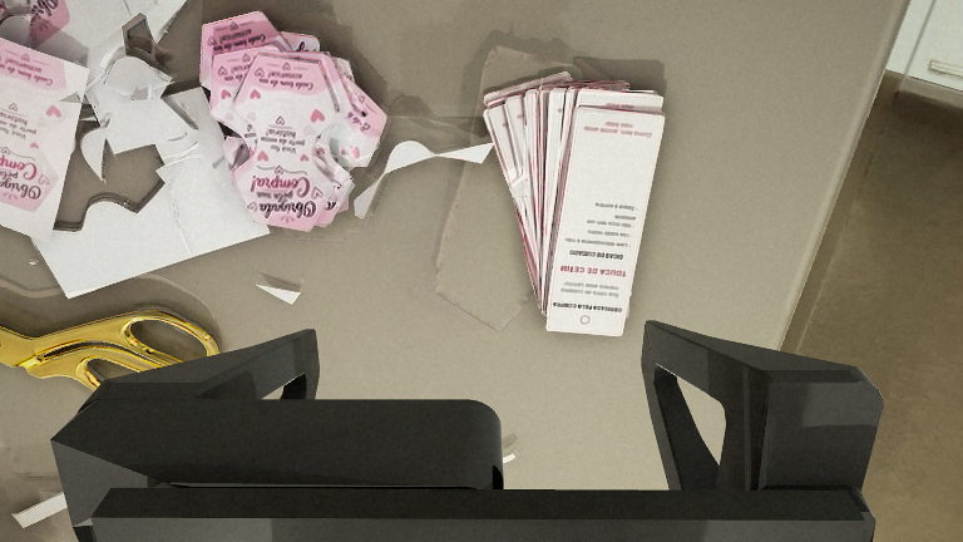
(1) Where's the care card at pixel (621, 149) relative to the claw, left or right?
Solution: Right.
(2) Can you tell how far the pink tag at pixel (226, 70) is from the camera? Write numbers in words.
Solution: Three hundred forty-four millimetres.
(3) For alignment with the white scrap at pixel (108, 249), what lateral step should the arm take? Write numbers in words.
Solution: Left by one hundred ninety-seven millimetres.
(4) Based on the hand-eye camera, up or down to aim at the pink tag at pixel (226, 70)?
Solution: Up.
